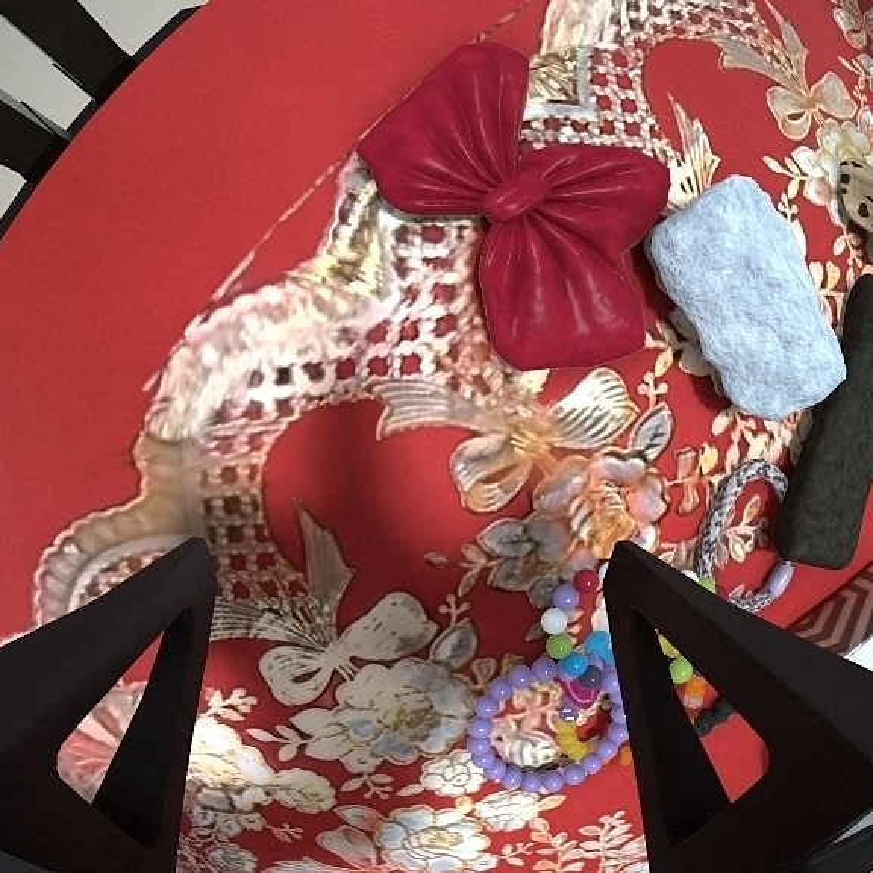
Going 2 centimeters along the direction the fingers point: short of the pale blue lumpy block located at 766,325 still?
Yep.
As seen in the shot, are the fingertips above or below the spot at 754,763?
Above.
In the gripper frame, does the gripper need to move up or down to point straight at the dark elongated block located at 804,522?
Down.
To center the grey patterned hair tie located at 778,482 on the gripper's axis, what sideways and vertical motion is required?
Right 14.6 centimeters, then down 3.0 centimeters.
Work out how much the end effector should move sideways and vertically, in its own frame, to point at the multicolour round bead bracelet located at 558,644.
Right 5.1 centimeters, then down 7.5 centimeters.
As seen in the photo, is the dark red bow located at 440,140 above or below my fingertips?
Above.
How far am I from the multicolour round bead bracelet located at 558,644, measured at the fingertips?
Roughly 9.7 centimeters.
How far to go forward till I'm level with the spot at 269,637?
Roughly 4.4 centimeters.
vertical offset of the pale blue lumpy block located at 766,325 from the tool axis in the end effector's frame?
Up 3.6 centimeters.
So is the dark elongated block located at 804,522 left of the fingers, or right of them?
Right.
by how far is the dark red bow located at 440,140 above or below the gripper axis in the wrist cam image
Up 8.2 centimeters.
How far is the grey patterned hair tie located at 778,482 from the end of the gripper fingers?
Roughly 16.2 centimeters.
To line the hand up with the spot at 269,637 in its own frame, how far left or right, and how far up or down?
Left 5.5 centimeters, then down 8.2 centimeters.
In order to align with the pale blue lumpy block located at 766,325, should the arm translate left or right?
Right.
